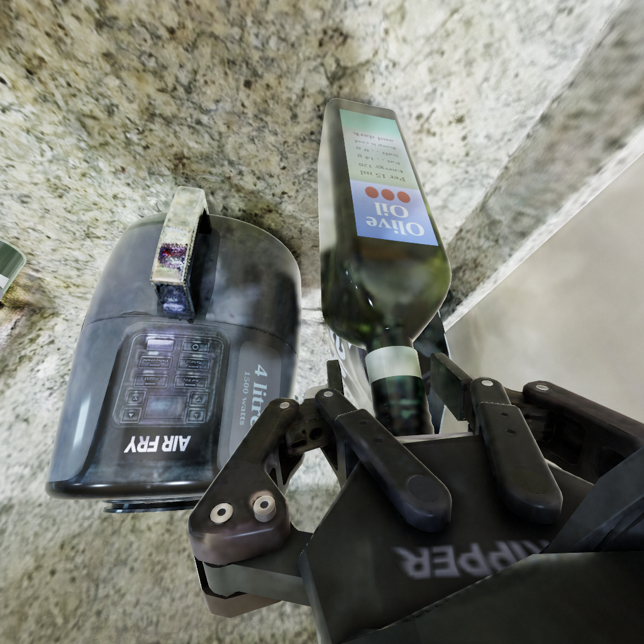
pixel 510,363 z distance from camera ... 32.9 centimetres
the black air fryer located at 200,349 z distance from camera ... 27.1 centimetres
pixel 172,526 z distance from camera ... 40.7 centimetres
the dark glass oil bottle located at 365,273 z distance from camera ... 15.5 centimetres
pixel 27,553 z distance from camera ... 37.1 centimetres
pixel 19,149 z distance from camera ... 29.5 centimetres
